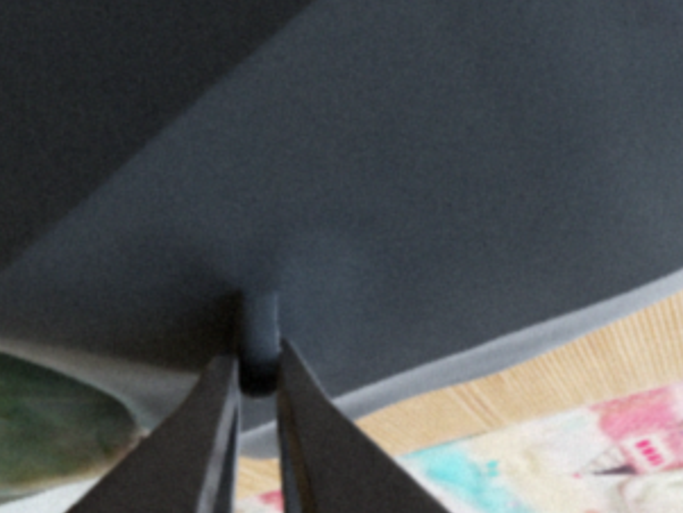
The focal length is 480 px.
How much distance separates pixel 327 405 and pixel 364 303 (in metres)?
0.039

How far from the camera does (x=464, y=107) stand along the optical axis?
81 mm

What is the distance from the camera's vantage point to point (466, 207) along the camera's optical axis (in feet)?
0.321

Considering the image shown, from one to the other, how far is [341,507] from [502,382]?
63.9 centimetres

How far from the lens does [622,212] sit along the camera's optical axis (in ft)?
0.356

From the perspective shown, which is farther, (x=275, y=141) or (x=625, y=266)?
(x=625, y=266)

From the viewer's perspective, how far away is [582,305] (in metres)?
0.138

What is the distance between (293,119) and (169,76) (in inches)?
0.83

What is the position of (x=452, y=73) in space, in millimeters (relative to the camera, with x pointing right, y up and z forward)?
(16, 27, 77)

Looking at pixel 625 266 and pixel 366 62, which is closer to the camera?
pixel 366 62

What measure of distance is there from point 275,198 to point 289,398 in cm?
3.7

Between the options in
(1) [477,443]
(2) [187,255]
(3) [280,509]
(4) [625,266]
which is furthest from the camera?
(3) [280,509]

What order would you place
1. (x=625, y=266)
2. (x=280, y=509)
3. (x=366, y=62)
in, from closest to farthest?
(x=366, y=62) < (x=625, y=266) < (x=280, y=509)

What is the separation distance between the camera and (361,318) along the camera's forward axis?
122mm

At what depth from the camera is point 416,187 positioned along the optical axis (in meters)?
0.092

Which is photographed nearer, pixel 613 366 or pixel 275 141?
pixel 275 141

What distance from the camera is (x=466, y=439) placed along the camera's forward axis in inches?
30.48

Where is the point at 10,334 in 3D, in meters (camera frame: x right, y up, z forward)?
(-0.090, -0.021, 0.116)

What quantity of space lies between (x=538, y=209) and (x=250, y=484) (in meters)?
0.888

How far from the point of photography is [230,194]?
3.44 inches

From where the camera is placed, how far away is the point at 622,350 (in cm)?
62.0

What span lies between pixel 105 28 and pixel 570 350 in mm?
630

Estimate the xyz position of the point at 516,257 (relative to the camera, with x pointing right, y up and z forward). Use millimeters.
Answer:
(37, 0, 113)
